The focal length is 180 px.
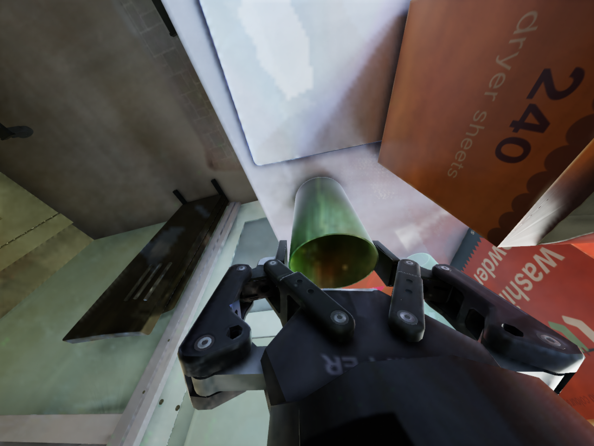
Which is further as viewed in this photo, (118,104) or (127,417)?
(118,104)

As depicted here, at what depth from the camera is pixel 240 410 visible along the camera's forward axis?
1.519 feet

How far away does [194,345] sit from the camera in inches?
2.41

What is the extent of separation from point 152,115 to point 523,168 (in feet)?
4.414

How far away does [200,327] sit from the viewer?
0.224ft

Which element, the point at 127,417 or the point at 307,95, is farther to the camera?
the point at 127,417

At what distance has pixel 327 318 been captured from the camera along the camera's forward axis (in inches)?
2.67

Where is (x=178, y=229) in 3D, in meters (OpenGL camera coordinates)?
(-0.679, -0.036, -1.022)

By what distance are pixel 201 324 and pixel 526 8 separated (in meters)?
0.167

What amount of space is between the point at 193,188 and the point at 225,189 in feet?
0.717

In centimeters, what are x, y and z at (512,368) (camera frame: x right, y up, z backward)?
(7.7, -5.2, -6.4)

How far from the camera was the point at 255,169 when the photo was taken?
191 mm

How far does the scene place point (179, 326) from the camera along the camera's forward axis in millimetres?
672

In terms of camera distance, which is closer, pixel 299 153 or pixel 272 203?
pixel 299 153

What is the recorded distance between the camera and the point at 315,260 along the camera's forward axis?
182 millimetres

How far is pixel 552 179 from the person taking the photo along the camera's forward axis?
63 millimetres

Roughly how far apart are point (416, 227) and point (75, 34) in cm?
146.1
